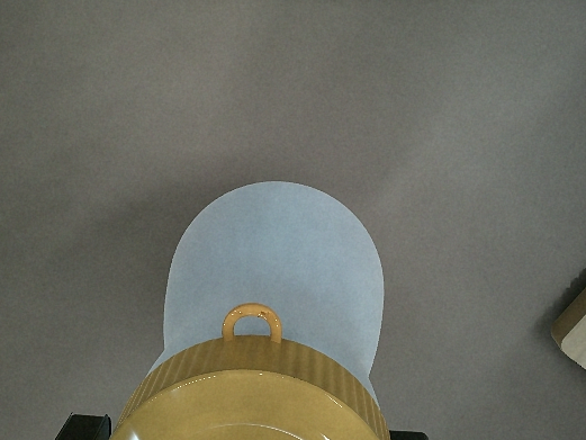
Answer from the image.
1. Looking at this photo, what's the depth of the spot at pixel (156, 102)? Round it.
33 cm
2. Can you see whether the spot at pixel (313, 239) or the spot at pixel (142, 430) is farther from the camera?
the spot at pixel (313, 239)
3. the camera and the spot at pixel (236, 315) less than 7.7 cm apart? (Y/N)
N
